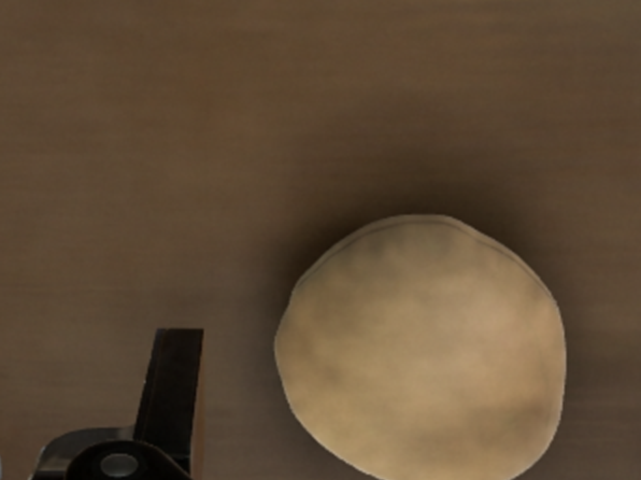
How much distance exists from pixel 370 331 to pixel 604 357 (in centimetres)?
6.4

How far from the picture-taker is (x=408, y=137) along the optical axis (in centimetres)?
19.5

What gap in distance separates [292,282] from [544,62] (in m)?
0.064

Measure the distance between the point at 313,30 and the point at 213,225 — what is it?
0.136 ft

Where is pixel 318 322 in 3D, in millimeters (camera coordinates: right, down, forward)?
(0, 14, 177)

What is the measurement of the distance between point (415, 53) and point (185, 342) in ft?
0.241

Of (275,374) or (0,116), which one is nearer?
(0,116)

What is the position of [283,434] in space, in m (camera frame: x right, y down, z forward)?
(-0.008, 0.040, 0.214)

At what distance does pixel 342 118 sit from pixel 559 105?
41 millimetres

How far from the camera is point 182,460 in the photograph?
0.123 m

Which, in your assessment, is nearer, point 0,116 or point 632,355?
point 0,116

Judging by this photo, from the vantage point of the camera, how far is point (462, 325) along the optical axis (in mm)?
172

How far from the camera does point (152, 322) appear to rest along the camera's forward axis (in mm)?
204

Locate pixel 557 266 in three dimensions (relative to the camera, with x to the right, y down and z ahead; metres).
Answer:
(0.047, 0.005, 0.205)

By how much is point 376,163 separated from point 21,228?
2.72 inches

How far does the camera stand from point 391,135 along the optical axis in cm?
19.4

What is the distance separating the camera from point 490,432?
176 mm

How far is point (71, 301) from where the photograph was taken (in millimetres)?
201

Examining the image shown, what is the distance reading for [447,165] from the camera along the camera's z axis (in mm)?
197

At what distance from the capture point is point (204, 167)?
0.637 feet
